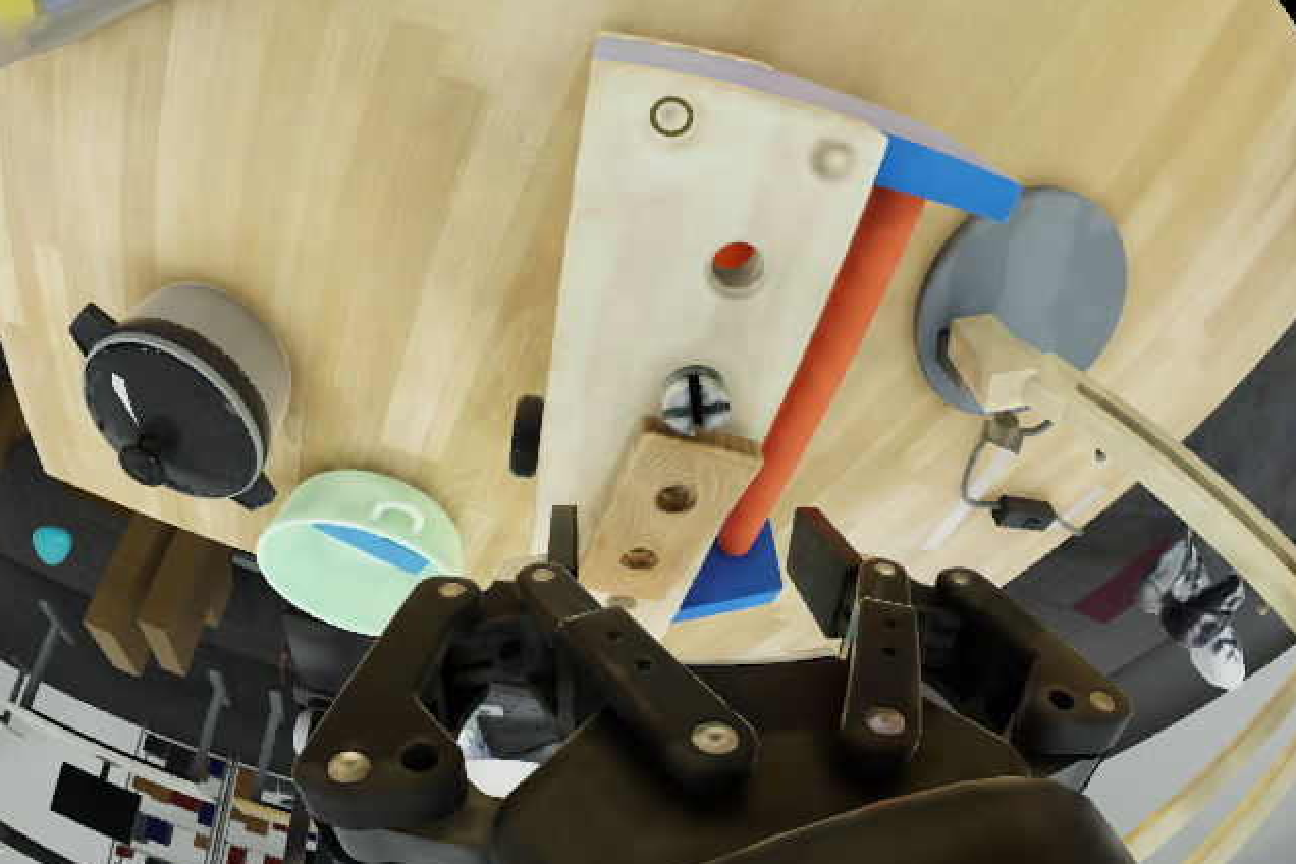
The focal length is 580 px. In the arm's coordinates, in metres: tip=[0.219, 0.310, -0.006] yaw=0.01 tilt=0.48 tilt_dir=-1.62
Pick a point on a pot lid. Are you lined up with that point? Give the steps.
Pot lid: at (147, 384)
Where the gripper would land: (678, 485)
Error right in the image ≈ -0.248 m
Error up in the image ≈ -0.005 m (measured in the arm's xy plane; from this camera angle, the point appears above the landing spot)
Image right, in the arm's axes = (cos(yaw), sin(yaw)) = (cos(0.01), sin(0.01)) = (1.000, 0.010)
Image up, in the arm's axes = (-sin(yaw), cos(yaw)) = (-0.010, 1.000)
Move = error right × image right + error up × image up = -0.248 × (1.000, 0.010) + (-0.005) × (-0.010, 1.000) = (-0.248, -0.007) m
New position = tip + move = (0.219, 0.310) + (-0.248, -0.007) = (-0.029, 0.303) m
Distance to move = √((-0.248)² + (-0.007)²) = 0.248 m
Lined up (within 0.02 m)? 0.248 ≥ 0.02, so no
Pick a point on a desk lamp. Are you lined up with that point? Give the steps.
Desk lamp: at (989, 282)
Where the gripper would land: (678, 485)
Error right in the image ≈ 0.174 m
Error up in the image ≈ 0.031 m
Image right, in the arm's axes = (cos(yaw), sin(yaw)) = (cos(0.01), sin(0.01)) = (1.000, 0.010)
Image up, in the arm's axes = (-sin(yaw), cos(yaw)) = (-0.010, 1.000)
Move = error right × image right + error up × image up = 0.174 × (1.000, 0.010) + 0.031 × (-0.010, 1.000) = (0.174, 0.033) m
New position = tip + move = (0.219, 0.310) + (0.174, 0.033) = (0.393, 0.343) m
Distance to move = √(0.174² + 0.033²) = 0.177 m
Lined up (within 0.02 m)? 0.177 ≥ 0.02, so no
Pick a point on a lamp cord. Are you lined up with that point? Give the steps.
Lamp cord: at (1023, 512)
Where the gripper would land: (678, 485)
Error right in the image ≈ 0.308 m
Error up in the image ≈ -0.143 m
Image right, in the arm's axes = (cos(yaw), sin(yaw)) = (cos(0.01), sin(0.01)) = (1.000, 0.010)
Image up, in the arm's axes = (-sin(yaw), cos(yaw)) = (-0.010, 1.000)
Move = error right × image right + error up × image up = 0.308 × (1.000, 0.010) + (-0.143) × (-0.010, 1.000) = (0.309, -0.140) m
New position = tip + move = (0.219, 0.310) + (0.309, -0.140) = (0.528, 0.170) m
Distance to move = √(0.309² + (-0.140)²) = 0.339 m
Lined up (within 0.02 m)? 0.339 ≥ 0.02, so no
